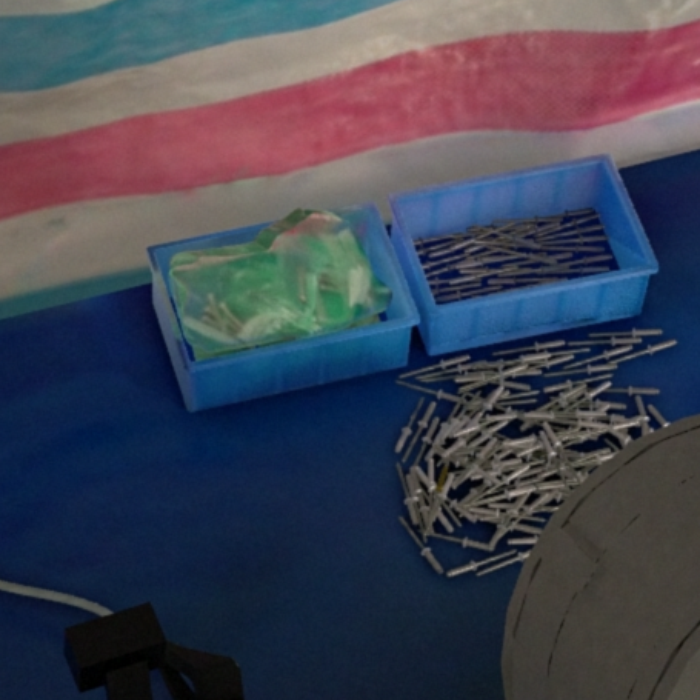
camera to the green packet located at x=225, y=308 distance pls
I need it in feet. No need to be exact.
~5 ft
So how far away from us is point x=416, y=610 in this picture in feet? No need to be exact.
~5 ft
Estimate how far from the lens the blue bin located at x=579, y=182 is. I need it in feet. No need to be exact.
~6 ft
Find the depth of the rivet located at x=519, y=474. I need it in feet. No need to be exact.
~5 ft
Is point x=536, y=2 more distant from the camera than 10 ft?
No
What's the depth of point x=494, y=379 in this frame in feet? No need to be exact.
~6 ft
